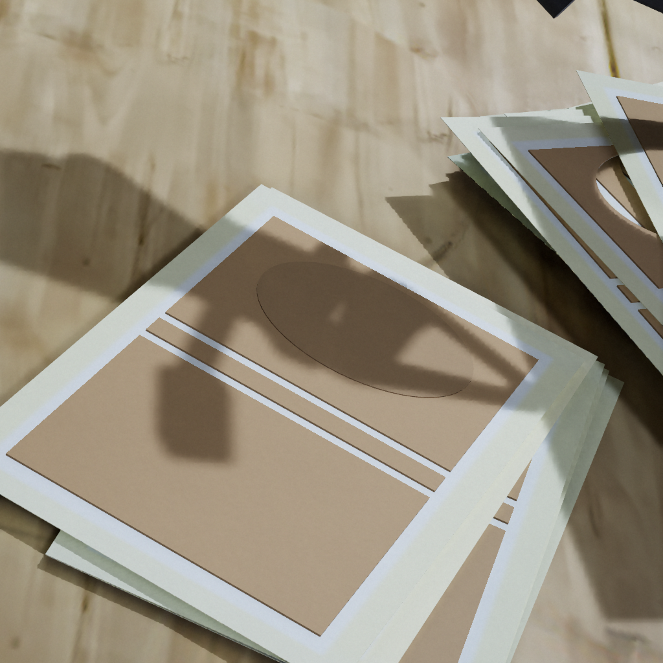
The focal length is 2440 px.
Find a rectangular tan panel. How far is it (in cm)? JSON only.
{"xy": [322, 314], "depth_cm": 99.6}
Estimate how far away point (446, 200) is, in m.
1.13
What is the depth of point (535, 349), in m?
1.03
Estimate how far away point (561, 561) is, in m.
0.93
